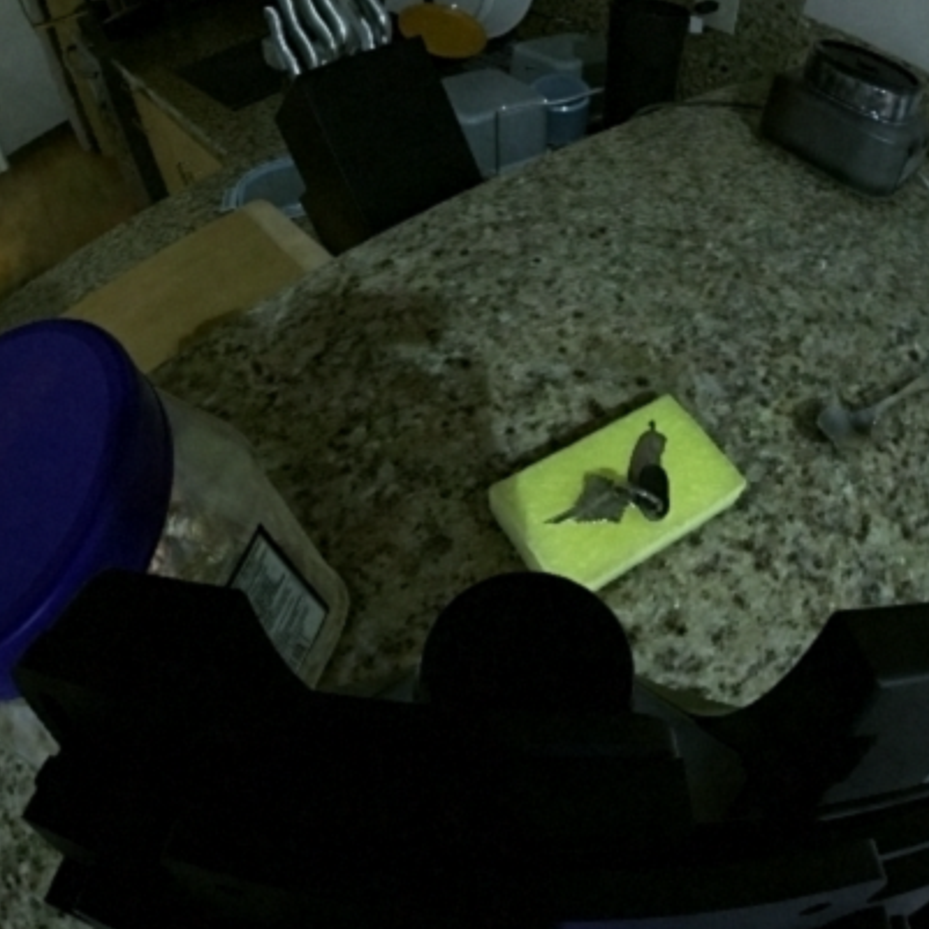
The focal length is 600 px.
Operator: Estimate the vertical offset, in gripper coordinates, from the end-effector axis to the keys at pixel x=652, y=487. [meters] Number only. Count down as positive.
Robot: 0.023
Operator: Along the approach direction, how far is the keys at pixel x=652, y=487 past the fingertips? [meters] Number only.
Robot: 0.135
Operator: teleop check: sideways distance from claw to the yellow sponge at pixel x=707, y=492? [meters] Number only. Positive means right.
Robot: 0.091
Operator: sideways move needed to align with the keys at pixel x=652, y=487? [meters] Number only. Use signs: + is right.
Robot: 0.061
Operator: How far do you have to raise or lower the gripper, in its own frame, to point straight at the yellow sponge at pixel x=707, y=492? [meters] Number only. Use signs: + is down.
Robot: 0.028
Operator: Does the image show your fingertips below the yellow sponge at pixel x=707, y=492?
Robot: yes
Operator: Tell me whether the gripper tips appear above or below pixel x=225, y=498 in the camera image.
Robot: below
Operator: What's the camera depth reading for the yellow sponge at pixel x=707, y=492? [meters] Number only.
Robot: 0.287
